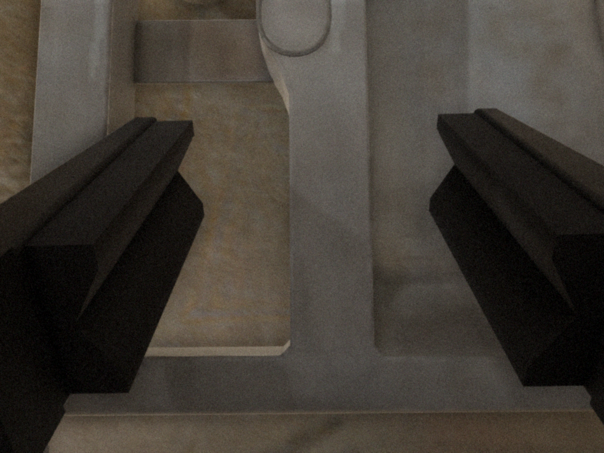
(1) Along the viewing direction, how far away is point 342,243? Answer in centimetres.
Solution: 10.2 cm.
(2) Along the viewing direction, how far away is point 555,445? Answer in centimetres.
Solution: 14.0 cm.
(3) Along the viewing direction, how far away is point 309,131? Answer in centimetres.
Solution: 10.5 cm.
(4) Along the viewing direction, how far away is point 463,13? Answer in centimetres.
Solution: 15.1 cm.
